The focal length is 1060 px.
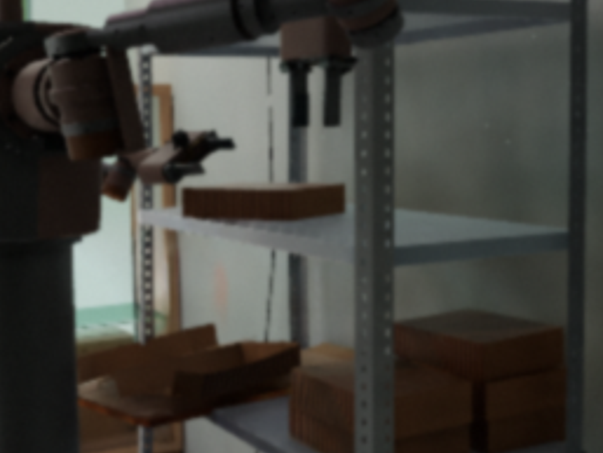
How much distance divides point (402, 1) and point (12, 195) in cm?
60.2

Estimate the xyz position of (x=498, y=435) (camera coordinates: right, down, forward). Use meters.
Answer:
(0.316, 0.335, 1.694)

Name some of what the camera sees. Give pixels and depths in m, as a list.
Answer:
- open brown cardboard box (186, 350): 2.441 m

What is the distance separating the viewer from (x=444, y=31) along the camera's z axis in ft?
6.47

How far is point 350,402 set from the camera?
163.3 cm

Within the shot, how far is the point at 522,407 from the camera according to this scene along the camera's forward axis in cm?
171.0

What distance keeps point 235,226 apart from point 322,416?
391 millimetres

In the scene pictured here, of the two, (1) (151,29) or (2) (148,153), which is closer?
(1) (151,29)

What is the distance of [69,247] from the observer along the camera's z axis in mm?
1638

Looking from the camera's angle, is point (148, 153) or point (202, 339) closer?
point (148, 153)

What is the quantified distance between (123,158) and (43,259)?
666mm

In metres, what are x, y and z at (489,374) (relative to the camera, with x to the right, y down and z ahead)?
(0.300, 0.237, 1.684)

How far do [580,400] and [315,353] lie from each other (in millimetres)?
865

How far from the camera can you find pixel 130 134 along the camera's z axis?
126.0 cm

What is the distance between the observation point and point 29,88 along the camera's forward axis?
1.35 m

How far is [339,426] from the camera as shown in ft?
5.47

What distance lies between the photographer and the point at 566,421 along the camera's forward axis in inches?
65.83

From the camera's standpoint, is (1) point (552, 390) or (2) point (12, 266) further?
(1) point (552, 390)
